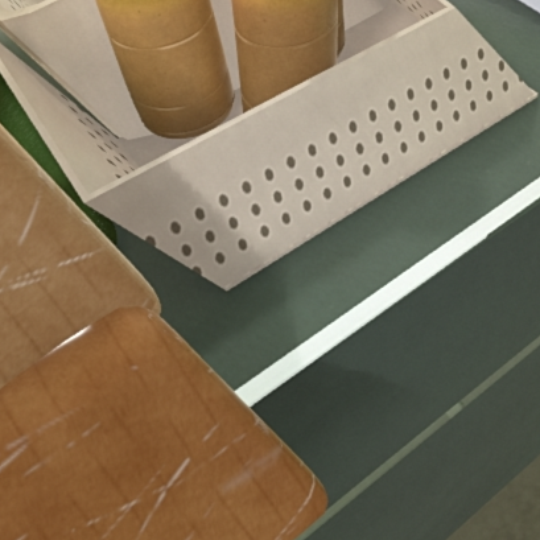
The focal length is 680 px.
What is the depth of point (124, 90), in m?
0.45
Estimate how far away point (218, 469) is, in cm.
28.0
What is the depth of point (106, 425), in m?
0.26
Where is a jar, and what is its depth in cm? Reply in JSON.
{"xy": [147, 11], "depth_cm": 38.7}
